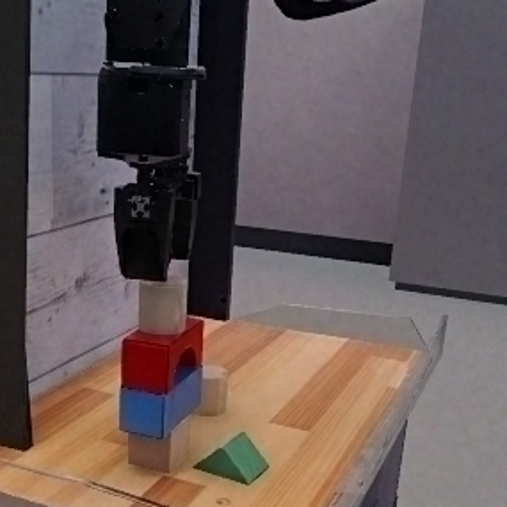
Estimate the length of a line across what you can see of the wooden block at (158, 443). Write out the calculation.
Physical size ≈ 4.0 cm
Edge pixels: (128, 443), (189, 443)
Apparent size = 189 - 128 = 61 px
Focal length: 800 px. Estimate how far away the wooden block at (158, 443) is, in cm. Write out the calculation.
Distance from the camera = focal length * physical size / apparent size = 800 * 4.0 / 61 = 52.5 cm
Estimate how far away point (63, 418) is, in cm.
56.4
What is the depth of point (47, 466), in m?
0.50
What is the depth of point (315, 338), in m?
0.76
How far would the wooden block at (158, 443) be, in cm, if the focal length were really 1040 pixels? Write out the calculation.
Distance from the camera = focal length * physical size / apparent size = 1040 * 4.0 / 61 = 68.2 cm
